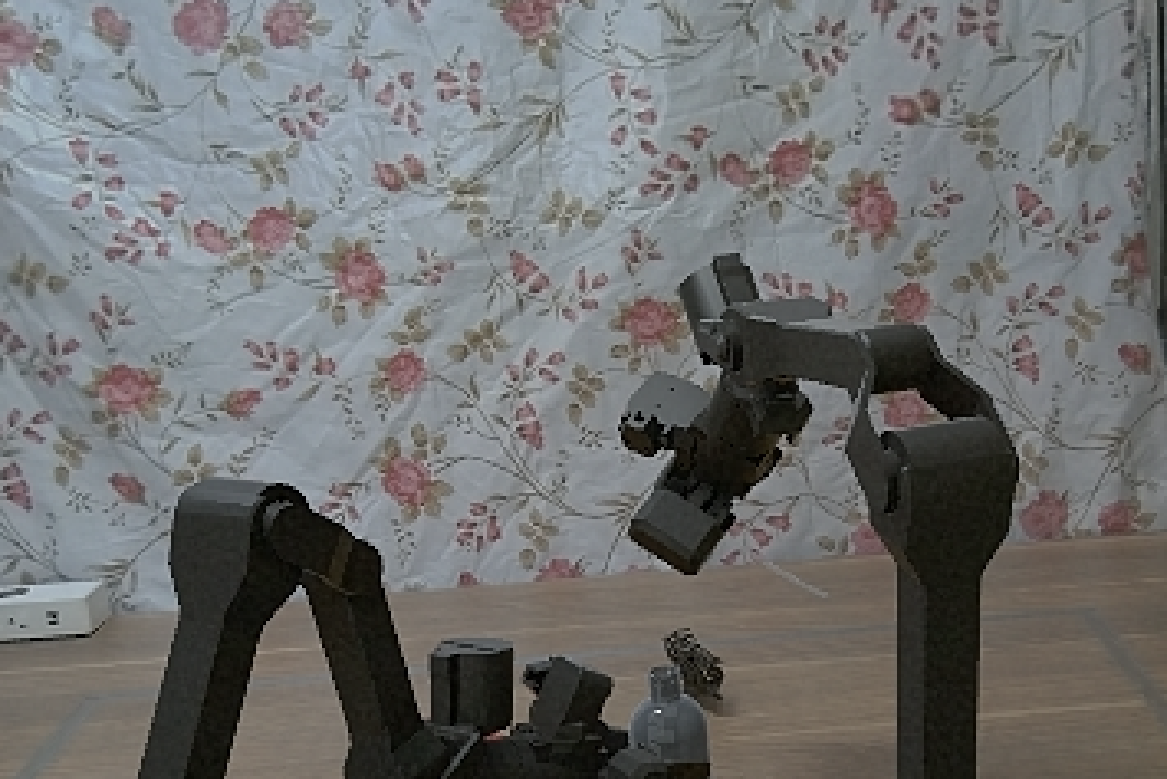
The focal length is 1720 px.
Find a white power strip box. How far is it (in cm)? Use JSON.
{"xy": [77, 603], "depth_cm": 192.8}
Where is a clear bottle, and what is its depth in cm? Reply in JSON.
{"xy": [682, 721], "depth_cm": 133.2}
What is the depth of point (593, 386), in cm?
201.4
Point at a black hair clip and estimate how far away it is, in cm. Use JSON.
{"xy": [695, 682], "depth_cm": 161.0}
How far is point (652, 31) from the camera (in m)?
1.917
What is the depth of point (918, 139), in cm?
197.7
